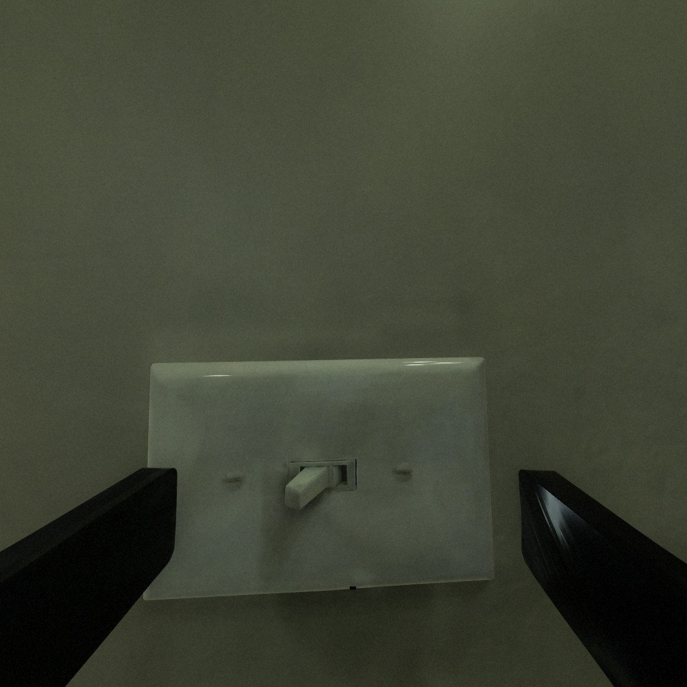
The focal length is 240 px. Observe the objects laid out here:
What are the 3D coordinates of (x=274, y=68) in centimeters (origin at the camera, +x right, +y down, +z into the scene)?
(-2.6, -11.5, 9.5)

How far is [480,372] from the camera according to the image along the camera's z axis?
88mm

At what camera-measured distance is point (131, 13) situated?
0.321 feet

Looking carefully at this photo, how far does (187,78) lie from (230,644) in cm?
21.6

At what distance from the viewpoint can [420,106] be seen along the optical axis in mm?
92

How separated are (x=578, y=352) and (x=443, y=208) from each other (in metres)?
0.08

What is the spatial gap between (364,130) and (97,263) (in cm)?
11.7

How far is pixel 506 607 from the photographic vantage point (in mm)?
95

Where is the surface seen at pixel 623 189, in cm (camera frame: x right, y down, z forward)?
(12.2, -6.7, 8.7)

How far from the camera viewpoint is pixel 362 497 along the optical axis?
92 mm

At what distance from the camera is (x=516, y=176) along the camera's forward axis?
0.09 m

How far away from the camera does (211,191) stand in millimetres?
98

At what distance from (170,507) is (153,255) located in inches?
3.42

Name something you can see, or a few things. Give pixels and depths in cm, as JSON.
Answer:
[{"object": "light switch toggle", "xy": [315, 475], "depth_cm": 8.7}]

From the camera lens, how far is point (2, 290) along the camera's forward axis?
0.10m
